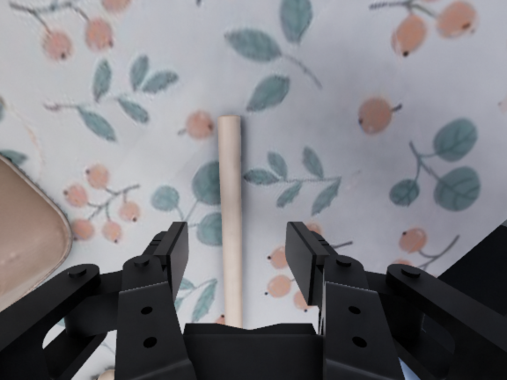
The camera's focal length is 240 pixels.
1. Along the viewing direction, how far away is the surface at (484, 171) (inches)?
7.5
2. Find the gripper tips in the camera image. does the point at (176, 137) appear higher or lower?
higher
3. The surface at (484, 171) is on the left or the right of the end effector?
right
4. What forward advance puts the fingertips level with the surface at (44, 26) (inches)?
2.9
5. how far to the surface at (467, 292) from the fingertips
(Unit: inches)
11.5
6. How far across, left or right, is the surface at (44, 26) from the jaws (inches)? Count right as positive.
-5.1
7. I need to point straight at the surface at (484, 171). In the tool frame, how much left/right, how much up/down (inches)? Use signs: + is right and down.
[7.6, -1.0]
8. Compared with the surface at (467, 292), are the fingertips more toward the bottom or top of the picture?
top
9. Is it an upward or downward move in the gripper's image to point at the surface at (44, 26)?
up
